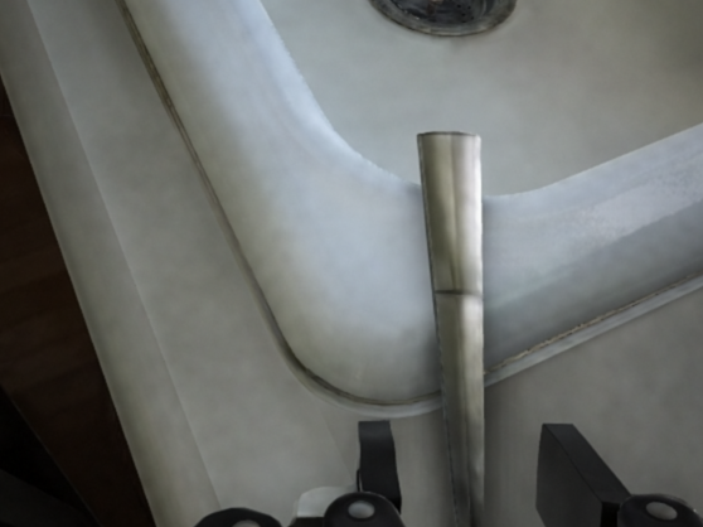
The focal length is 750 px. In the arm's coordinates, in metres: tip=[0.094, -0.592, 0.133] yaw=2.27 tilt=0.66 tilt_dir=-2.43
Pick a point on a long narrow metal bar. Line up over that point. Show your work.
Long narrow metal bar: at (457, 296)
Where the gripper would land: (437, 492)
Error right in the image ≈ 0.006 m
Error up in the image ≈ 0.050 m
Image right, in the arm's axes = (cos(yaw), sin(yaw)) = (cos(2.27), sin(2.27)) = (-0.644, 0.765)
Image up, in the arm's axes = (-sin(yaw), cos(yaw)) = (-0.765, -0.644)
Move = error right × image right + error up × image up = 0.006 × (-0.644, 0.765) + 0.050 × (-0.765, -0.644) = (-0.042, -0.028) m
Goal = tip + move = (0.094, -0.592) + (-0.042, -0.028) = (0.052, -0.620) m
Length of the move = √((-0.042)² + (-0.028)²) = 0.050 m
Lined up before moving (within 0.02 m)? 0.050 ≥ 0.02, so no
